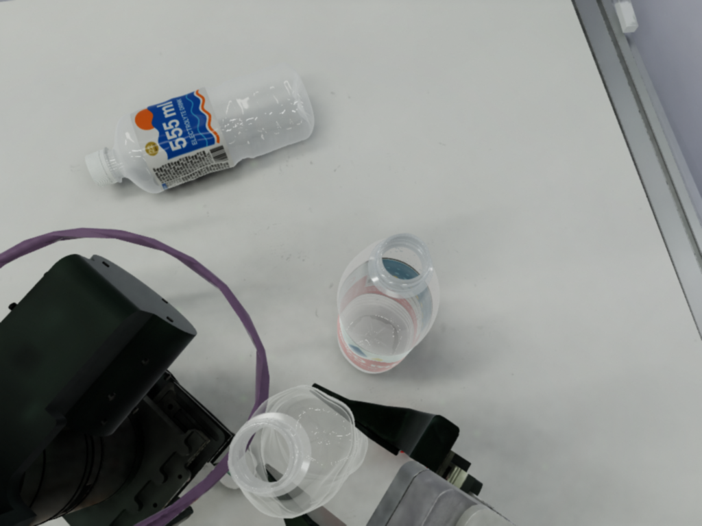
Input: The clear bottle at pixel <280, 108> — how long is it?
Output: 18.6 centimetres
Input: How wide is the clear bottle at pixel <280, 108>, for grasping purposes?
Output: 7.1 centimetres
